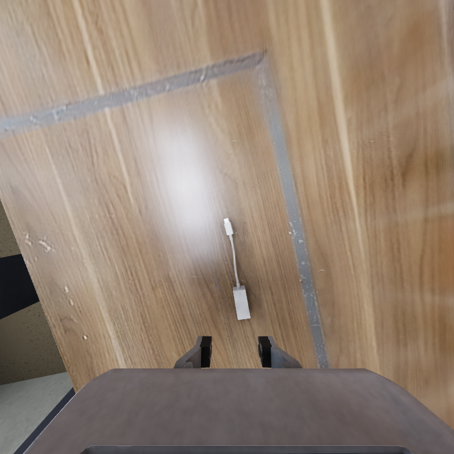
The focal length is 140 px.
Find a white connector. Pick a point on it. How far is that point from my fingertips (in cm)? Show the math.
Where the fingertips would meet: at (234, 341), depth ≈ 14.5 cm
White connector: at (243, 297), depth ≈ 21.8 cm
Ahead = object depth - fingertip depth = 21.8 - 14.5 = 7.3 cm
Right of the fingertips ≈ 1.8 cm
Down from the fingertips ≈ -0.9 cm
Total distance = √(ahead² + right² + down²) = √(7.3² + 1.8² + (-0.9)²) = 7.6 cm
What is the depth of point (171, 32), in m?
0.197
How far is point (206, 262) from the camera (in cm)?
22.9
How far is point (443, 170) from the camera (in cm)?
21.3
